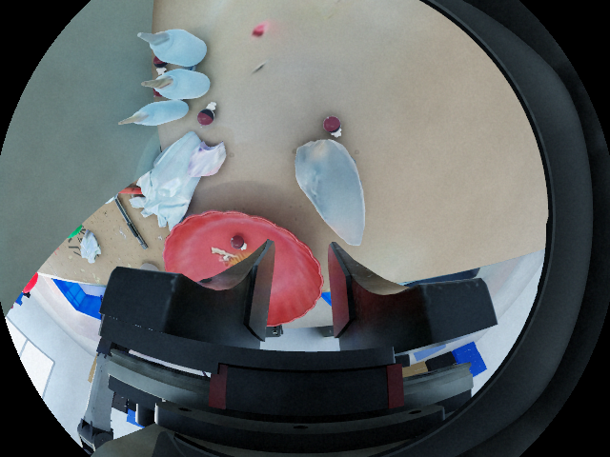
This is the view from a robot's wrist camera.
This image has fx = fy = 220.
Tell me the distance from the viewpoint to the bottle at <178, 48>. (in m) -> 0.123 meters
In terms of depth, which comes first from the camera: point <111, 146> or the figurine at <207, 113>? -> point <111, 146>
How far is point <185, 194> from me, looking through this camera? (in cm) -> 24.4 centimeters
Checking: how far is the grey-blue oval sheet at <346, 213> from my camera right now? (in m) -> 0.232 meters
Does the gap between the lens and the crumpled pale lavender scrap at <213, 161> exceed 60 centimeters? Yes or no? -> no
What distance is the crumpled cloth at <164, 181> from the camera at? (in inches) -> 8.2 inches
